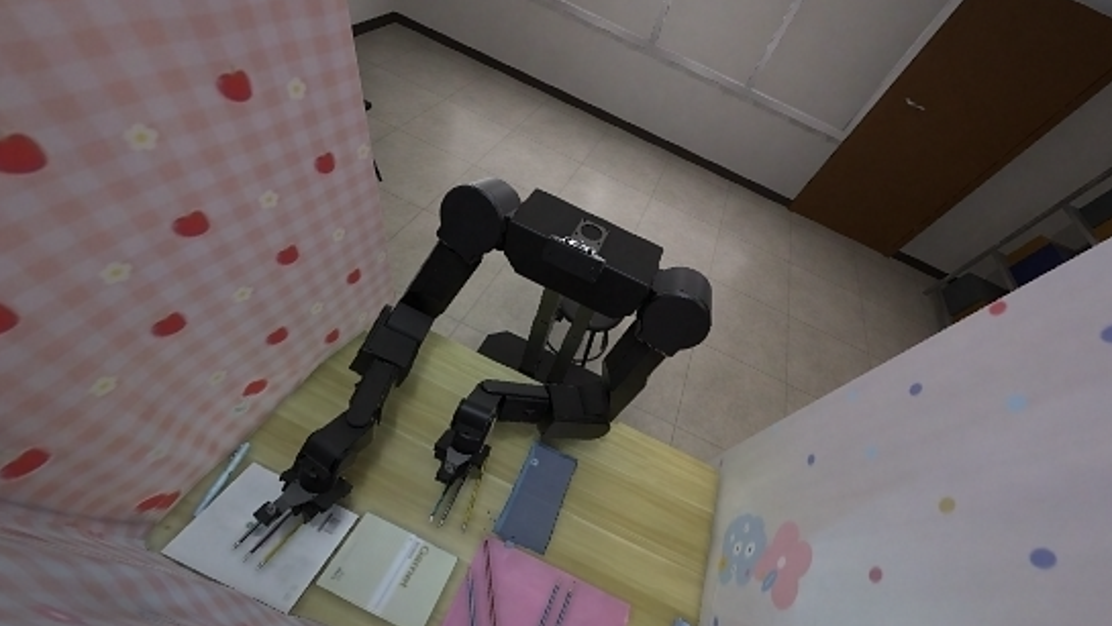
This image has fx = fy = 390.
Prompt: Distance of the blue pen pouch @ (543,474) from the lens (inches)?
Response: 36.5in

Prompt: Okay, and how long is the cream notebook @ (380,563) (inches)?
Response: 8.2in

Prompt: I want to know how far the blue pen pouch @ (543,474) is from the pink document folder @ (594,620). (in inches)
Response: 12.0in

